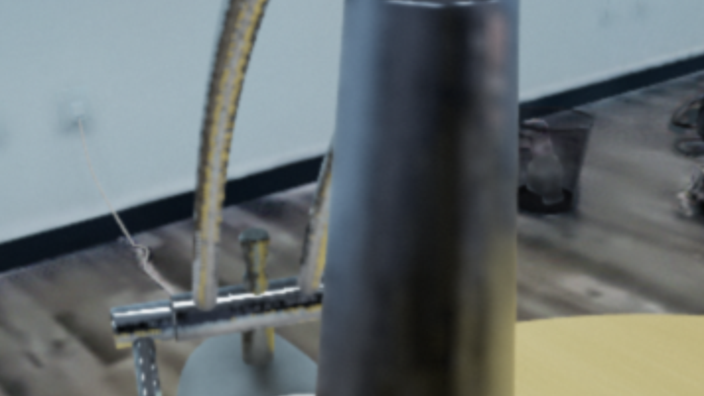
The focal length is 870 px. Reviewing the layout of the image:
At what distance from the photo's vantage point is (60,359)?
1.78 metres

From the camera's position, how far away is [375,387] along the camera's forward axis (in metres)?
0.10

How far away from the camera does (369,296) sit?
9.4cm

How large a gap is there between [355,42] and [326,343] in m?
0.04

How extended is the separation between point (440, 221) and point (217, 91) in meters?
0.07

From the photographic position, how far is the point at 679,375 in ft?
1.47

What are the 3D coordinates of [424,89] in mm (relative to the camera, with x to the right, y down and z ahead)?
(7, -11, 86)

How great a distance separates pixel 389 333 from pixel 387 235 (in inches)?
0.45

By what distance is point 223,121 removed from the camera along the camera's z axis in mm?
153

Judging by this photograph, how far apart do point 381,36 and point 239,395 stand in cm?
15.2

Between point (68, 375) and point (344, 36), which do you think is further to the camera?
point (68, 375)

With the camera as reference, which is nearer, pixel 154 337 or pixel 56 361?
pixel 154 337

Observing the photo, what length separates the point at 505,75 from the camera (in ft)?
0.29

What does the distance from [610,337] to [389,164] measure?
42.7cm

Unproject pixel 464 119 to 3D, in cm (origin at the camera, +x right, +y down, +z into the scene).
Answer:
(1.1, -0.8, 8.7)

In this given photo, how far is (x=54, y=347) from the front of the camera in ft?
5.99

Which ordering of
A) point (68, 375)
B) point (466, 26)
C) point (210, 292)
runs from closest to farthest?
point (466, 26) → point (210, 292) → point (68, 375)

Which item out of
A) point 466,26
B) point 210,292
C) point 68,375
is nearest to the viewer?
point 466,26

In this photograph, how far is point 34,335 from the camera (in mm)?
1871

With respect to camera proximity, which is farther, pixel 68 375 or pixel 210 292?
pixel 68 375

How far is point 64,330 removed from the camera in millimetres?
1896

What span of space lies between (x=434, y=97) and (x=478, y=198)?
0.47 inches

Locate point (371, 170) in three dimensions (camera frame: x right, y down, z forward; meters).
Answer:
(0.002, -0.003, 0.090)
